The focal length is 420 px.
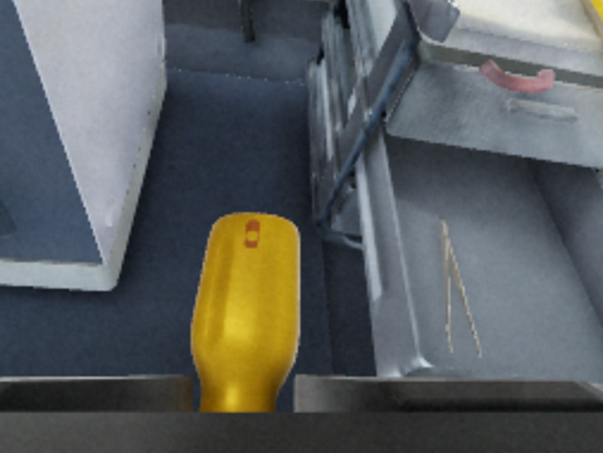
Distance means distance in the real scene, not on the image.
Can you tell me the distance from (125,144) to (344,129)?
0.12 meters

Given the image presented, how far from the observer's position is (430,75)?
0.17 m

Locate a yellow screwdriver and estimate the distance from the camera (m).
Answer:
(227, 315), 0.104 m

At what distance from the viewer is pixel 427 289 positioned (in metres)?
0.21

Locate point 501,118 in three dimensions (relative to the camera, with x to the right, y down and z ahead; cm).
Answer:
(8.9, -5.2, 19.2)

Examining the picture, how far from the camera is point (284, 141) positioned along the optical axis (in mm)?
315

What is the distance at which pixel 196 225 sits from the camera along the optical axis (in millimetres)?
264

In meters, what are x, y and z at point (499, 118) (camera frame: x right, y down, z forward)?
(0.088, -0.052, 0.192)

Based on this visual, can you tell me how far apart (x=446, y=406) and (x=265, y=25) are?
42.1cm

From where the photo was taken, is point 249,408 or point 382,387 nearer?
point 382,387

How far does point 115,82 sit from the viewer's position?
0.17 metres

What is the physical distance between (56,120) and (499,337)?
0.659ft

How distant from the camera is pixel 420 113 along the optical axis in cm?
18.9

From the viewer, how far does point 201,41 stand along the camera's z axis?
358 mm

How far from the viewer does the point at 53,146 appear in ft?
0.43

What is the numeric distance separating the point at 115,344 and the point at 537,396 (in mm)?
222
